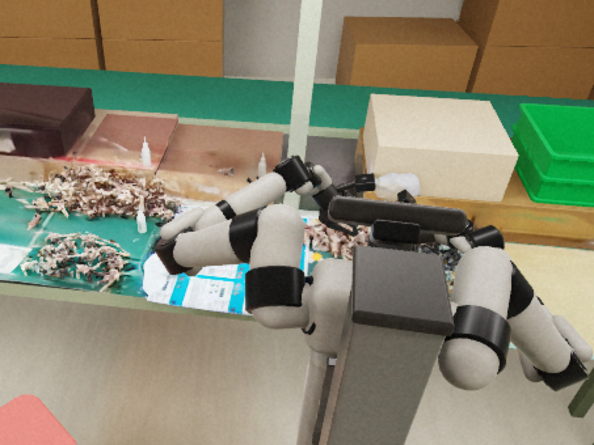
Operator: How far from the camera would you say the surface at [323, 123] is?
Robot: 211 centimeters
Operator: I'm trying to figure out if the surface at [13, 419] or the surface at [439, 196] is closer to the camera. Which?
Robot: the surface at [13, 419]
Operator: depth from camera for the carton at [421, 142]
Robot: 154 centimeters
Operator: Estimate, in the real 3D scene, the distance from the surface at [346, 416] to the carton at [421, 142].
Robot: 95 centimeters
